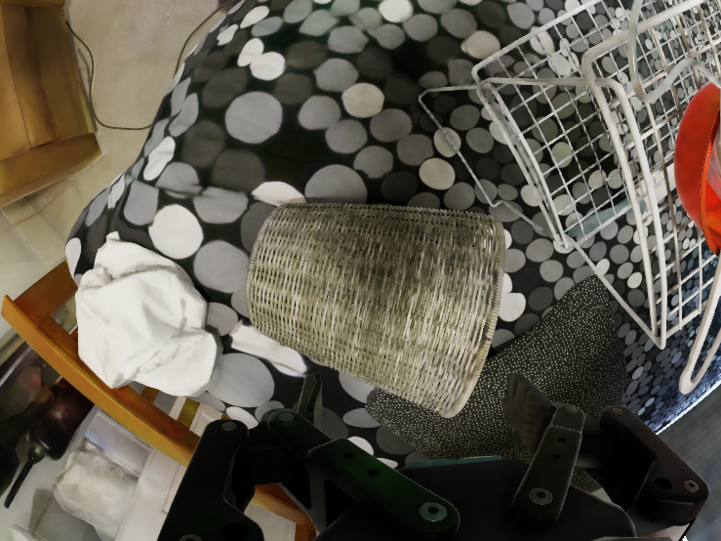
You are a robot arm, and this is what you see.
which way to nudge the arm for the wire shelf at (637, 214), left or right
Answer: The answer is right.
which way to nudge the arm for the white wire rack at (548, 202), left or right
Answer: The answer is right.
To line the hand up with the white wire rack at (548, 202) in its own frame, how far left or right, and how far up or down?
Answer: The gripper should go 0.193 m to the right and 0.109 m up.
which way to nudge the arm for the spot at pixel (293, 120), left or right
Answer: The answer is left.
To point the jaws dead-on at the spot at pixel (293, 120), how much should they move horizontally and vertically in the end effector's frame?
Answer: The sideways and vertical offset from the gripper's axis to the spot at pixel (293, 120) is 0.113 m to the left and 0.226 m up.
